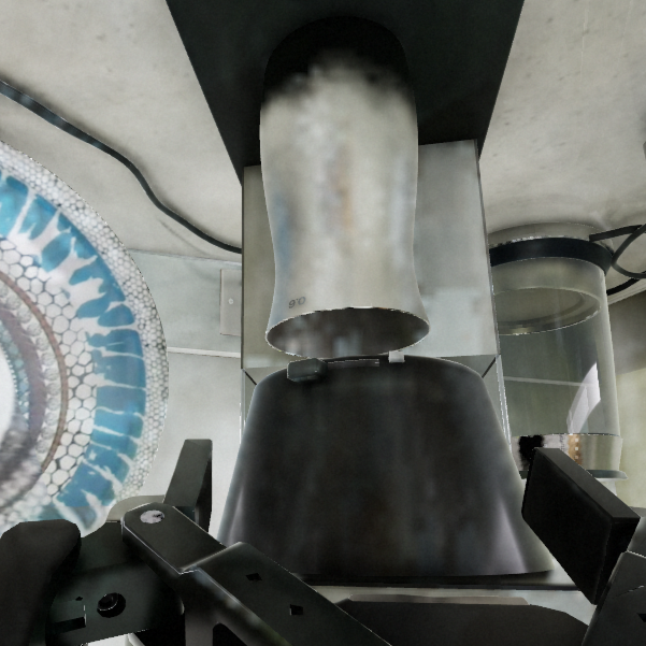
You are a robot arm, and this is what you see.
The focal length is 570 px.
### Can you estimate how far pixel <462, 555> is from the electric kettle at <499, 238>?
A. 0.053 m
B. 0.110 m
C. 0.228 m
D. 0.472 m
D

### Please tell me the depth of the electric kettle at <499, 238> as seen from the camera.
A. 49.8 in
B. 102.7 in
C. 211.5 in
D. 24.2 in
D

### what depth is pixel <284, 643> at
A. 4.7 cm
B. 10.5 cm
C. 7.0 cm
C

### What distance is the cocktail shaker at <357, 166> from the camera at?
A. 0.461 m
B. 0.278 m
B

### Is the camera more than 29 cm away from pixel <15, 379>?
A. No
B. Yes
B

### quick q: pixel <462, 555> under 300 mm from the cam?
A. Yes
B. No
A

